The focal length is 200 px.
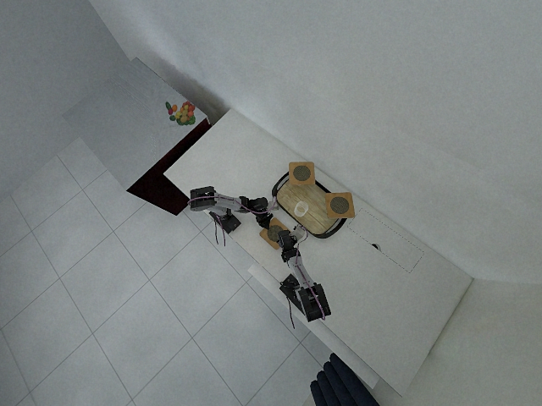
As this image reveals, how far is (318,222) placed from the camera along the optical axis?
128.4 centimetres

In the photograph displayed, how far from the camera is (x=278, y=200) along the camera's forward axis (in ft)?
4.336

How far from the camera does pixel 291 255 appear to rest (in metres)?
0.954

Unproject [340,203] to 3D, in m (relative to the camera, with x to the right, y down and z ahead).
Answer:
(0.389, 0.002, 1.192)

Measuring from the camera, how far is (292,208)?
1307 mm

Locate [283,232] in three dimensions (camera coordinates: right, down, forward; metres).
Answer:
(0.061, 0.147, 1.042)

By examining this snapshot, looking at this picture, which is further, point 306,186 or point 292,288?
point 306,186

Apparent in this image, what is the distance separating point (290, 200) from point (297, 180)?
0.152m

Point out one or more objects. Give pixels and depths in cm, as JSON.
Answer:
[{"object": "square coaster", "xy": [307, 172], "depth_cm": 124.4}]

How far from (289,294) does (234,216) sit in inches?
21.82

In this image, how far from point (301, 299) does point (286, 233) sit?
329 mm

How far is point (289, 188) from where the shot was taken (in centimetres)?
134.5

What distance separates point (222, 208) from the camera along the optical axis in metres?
1.086

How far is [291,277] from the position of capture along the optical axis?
117.7cm

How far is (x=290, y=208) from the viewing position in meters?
1.307

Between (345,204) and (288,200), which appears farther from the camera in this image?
(288,200)

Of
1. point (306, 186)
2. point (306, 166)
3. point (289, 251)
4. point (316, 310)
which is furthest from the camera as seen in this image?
point (306, 186)

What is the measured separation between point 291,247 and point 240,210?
12.52 inches
